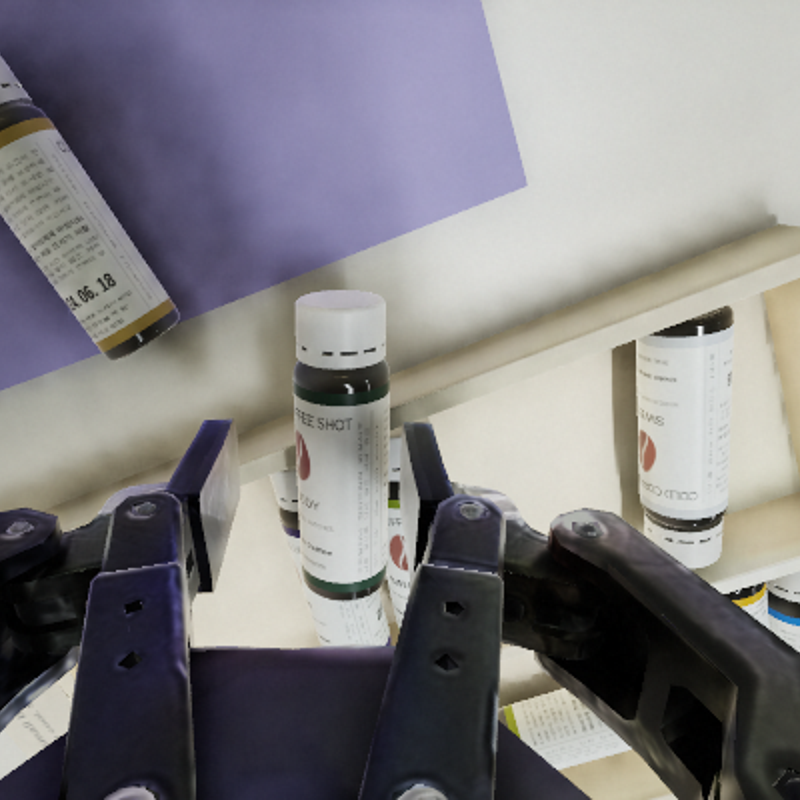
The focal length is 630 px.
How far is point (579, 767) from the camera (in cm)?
24.4
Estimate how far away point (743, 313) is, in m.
0.18
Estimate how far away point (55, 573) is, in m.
0.10
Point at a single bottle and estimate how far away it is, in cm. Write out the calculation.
Location: (69, 253)
Edges: (30, 253), (104, 202)
Span in the image = √((104 - 30)² + (253 - 202)²) = 90 px
Actual span ≈ 2.3 cm
Depth = focal length · actual span / span in the image = 630 · 2.3 / 90 = 16.1 cm
